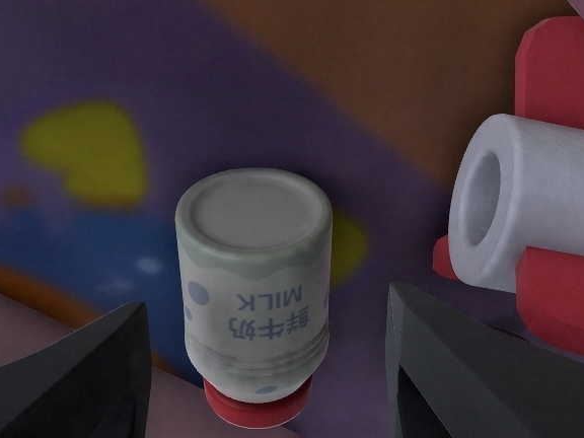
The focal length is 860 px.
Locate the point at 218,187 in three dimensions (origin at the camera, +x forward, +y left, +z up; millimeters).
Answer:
(149, 13, 6)

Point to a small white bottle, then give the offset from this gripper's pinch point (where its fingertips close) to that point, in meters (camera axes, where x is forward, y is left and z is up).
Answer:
(267, 334), offset (0.006, 0.000, -0.002)

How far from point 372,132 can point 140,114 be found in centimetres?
4.0

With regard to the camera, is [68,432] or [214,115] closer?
[68,432]

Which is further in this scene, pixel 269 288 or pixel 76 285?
pixel 76 285

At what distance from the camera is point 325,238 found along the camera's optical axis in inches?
5.51

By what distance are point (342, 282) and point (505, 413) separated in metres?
0.099

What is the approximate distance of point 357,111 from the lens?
0.147 metres

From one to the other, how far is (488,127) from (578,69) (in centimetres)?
1.6

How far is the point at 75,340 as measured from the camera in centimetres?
10.7

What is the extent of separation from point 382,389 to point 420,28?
8.5 centimetres

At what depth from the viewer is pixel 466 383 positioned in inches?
3.32

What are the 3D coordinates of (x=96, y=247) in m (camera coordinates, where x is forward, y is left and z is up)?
(0.164, 0.037, -0.005)

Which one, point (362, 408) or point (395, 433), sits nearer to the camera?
point (395, 433)

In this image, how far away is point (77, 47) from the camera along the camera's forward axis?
0.139m

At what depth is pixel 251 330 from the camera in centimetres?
14.2

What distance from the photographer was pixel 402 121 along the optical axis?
14.9 cm

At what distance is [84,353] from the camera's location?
0.330 ft
